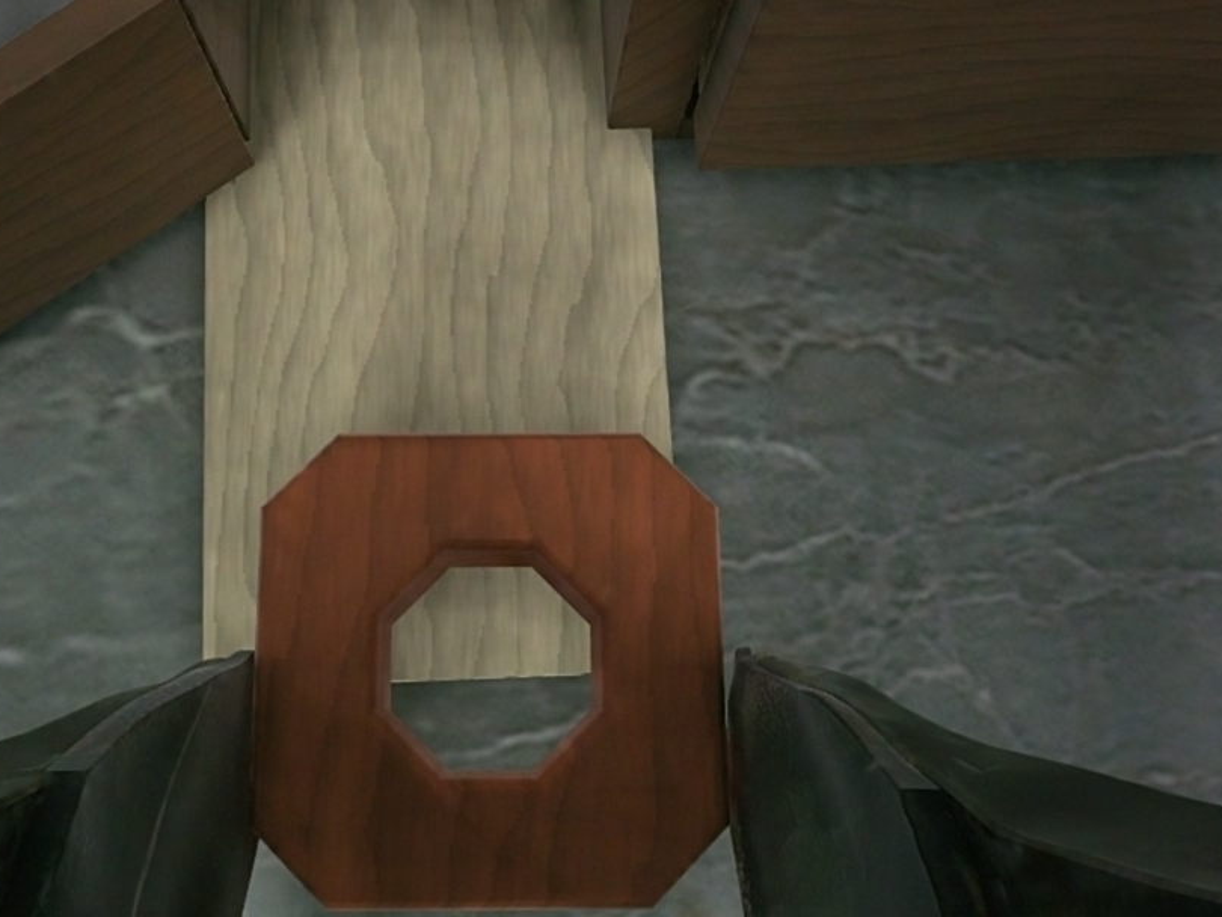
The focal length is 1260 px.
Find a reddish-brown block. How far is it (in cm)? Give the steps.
Position in the image: (620, 534)
Edges: (488, 433), (488, 910)
Apparent size = 910 − 433 = 477 px
Real size ≈ 4.2 cm
Depth = focal length × real size ÷ apparent size = 1260 × 4.2 ÷ 477 = 11.1 cm
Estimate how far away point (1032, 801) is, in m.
0.065
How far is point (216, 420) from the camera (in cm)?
16.2
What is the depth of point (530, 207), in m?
0.168
